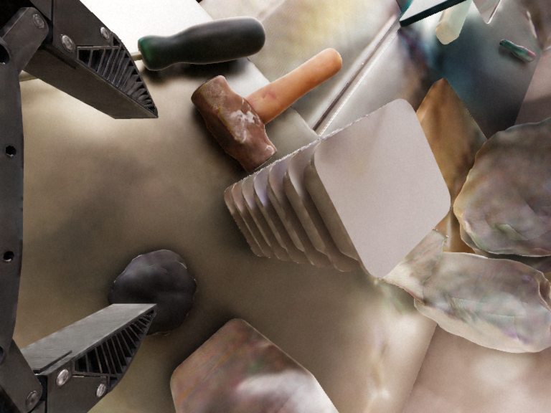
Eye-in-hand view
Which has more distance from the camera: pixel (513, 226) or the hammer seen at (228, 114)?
pixel (513, 226)
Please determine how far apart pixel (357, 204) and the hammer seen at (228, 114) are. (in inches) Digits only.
5.6
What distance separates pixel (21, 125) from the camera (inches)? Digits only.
2.7
